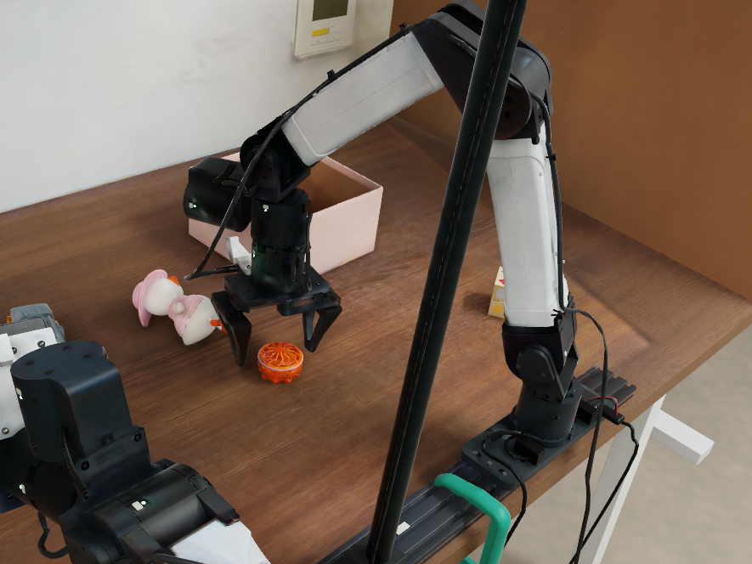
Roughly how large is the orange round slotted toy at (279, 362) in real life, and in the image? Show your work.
Real span: about 5.1 cm
Endpoints: (257, 362), (302, 362)
Span in the image = 302 - 257 = 45 px
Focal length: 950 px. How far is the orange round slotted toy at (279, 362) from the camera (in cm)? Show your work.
Depth = focal length * real span / span in the image = 950 * 5.1 / 45 = 107.7 cm
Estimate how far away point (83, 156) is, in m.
1.348
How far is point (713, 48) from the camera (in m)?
1.329
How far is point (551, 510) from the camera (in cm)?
204.6
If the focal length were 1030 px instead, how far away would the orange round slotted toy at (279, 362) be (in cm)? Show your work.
Depth = focal length * real span / span in the image = 1030 * 5.1 / 45 = 116.7 cm
